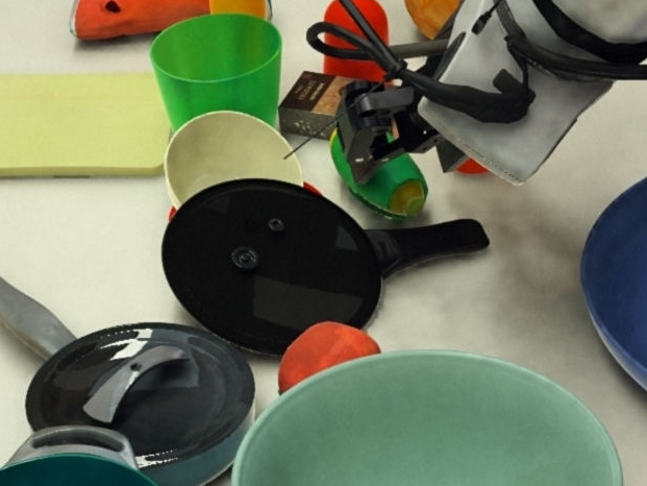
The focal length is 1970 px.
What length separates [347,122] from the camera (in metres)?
1.035

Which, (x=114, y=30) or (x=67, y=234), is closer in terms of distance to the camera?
(x=67, y=234)

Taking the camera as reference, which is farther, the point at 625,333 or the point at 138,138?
the point at 138,138

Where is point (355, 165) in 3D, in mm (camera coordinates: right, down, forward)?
(18, -44, 1114)

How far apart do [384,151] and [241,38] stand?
158mm

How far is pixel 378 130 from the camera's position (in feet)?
3.368

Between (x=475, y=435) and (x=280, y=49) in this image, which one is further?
(x=280, y=49)

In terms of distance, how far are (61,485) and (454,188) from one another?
1.226 ft

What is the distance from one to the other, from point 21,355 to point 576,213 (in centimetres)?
32.9

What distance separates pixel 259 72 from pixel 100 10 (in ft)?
0.689

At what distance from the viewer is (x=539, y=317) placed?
1.065 meters

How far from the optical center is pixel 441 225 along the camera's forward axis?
1.111 m

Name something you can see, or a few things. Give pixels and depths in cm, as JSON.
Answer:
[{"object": "light yellow green cutting board", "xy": [88, 140], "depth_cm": 120.8}, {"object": "black pan", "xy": [276, 288], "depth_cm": 107.1}]

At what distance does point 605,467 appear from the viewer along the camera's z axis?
848mm

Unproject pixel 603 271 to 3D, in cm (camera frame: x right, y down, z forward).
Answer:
(15.2, 1.5, 106.3)

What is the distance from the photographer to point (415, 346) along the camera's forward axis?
1049mm

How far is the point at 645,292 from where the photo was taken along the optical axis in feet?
3.490

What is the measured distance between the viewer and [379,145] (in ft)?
3.521
